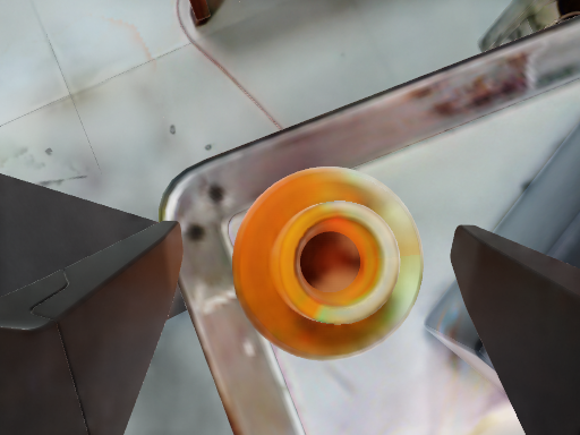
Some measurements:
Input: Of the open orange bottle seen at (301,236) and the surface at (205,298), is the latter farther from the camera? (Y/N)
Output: Y
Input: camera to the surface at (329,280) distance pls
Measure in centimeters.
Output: 9 centimeters
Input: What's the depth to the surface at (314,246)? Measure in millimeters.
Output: 86 millimeters
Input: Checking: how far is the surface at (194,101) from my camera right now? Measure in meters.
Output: 0.86 meters
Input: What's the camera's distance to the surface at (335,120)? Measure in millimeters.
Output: 176 millimeters
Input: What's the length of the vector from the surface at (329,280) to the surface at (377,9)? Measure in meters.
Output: 0.92 meters
